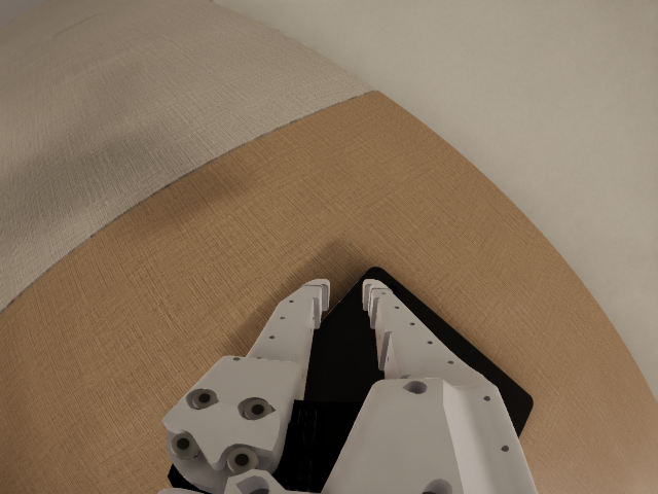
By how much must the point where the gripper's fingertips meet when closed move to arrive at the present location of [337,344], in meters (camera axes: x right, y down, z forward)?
(0.004, 0.035, 0.028)

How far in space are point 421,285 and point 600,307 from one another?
24.0cm

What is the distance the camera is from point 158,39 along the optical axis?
0.312m

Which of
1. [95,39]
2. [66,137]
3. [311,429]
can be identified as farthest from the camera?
[95,39]

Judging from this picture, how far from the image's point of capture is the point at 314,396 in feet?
0.444

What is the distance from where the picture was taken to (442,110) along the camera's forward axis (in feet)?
0.885

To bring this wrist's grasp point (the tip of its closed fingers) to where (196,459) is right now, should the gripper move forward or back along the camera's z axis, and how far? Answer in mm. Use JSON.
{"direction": "back", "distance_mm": 87}

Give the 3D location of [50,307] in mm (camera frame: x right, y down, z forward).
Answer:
(-190, 41, 139)

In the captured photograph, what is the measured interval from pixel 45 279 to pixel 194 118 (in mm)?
186

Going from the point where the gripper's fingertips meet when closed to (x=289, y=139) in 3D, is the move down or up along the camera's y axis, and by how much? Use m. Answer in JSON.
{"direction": "up", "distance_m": 0.107}

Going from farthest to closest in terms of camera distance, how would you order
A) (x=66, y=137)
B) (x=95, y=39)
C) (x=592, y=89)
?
(x=95, y=39) > (x=66, y=137) > (x=592, y=89)

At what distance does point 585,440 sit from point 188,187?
397 mm

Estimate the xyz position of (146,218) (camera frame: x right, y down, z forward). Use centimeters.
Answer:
(-12.9, -2.0, 18.5)

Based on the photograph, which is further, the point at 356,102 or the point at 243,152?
the point at 356,102

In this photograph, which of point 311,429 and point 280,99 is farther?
point 280,99

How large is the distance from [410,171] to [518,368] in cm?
18.6

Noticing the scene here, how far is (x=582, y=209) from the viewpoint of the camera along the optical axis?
207 millimetres

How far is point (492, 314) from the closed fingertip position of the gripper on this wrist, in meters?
0.148

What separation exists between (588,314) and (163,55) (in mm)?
575

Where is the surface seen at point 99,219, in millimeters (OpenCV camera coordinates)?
(-170, -20, 176)

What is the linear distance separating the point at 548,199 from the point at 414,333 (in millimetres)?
249

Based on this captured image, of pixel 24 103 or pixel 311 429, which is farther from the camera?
pixel 24 103

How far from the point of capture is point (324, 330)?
0.153 metres

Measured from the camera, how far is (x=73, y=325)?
0.139 m

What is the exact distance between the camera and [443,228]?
0.745 ft

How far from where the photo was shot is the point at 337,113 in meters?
0.272

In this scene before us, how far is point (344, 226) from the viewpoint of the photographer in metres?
0.210
